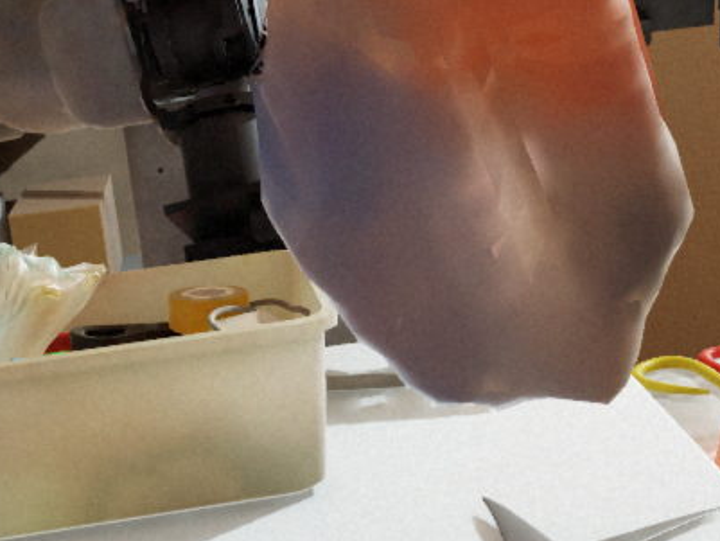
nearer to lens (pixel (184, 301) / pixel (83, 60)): pixel (184, 301)
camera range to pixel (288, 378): 92.6 centimeters
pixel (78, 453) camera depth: 92.3 centimeters
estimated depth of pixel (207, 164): 114.3 centimeters
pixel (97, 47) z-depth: 123.6 centimeters
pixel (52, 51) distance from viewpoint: 129.1 centimeters
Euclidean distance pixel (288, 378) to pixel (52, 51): 44.4 centimeters
